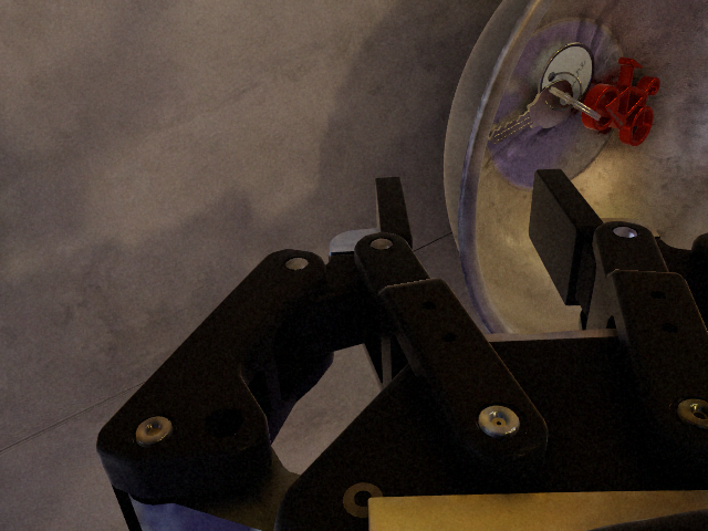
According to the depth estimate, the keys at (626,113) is 273mm from the camera.
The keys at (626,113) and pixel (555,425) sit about 234mm from each other.
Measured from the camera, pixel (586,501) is 69mm away.
